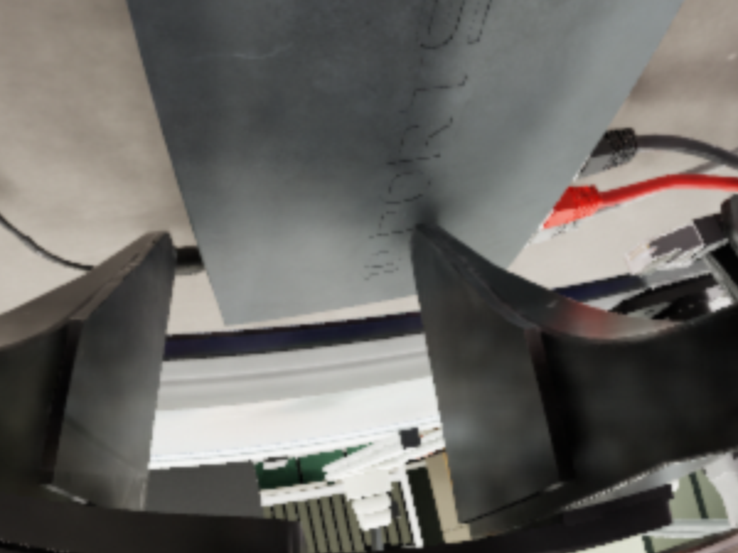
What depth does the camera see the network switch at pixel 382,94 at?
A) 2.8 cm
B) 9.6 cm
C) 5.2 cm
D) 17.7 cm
B
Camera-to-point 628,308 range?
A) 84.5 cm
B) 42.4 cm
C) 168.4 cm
B
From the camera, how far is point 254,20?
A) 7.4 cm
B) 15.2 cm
A
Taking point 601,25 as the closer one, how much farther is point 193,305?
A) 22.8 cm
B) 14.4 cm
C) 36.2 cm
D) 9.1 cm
B
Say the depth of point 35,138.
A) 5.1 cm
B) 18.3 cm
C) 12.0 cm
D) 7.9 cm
C
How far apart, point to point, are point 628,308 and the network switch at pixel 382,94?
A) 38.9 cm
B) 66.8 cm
A
